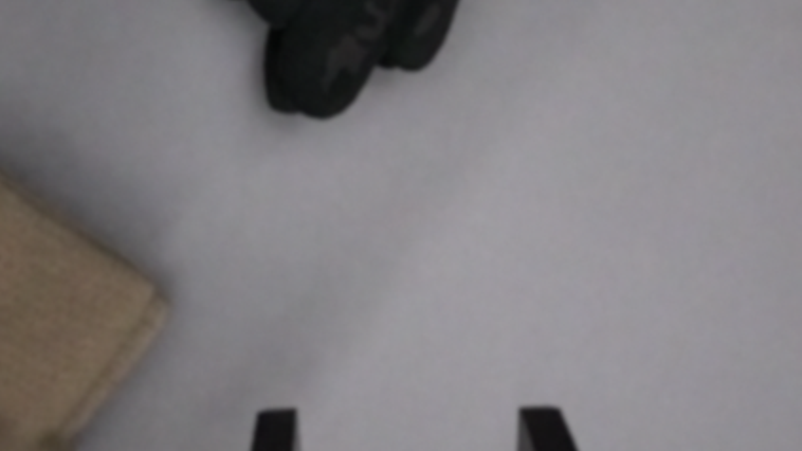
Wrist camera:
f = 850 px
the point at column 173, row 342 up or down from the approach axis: down
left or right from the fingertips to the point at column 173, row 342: left
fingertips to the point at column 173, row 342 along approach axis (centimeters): 9.4
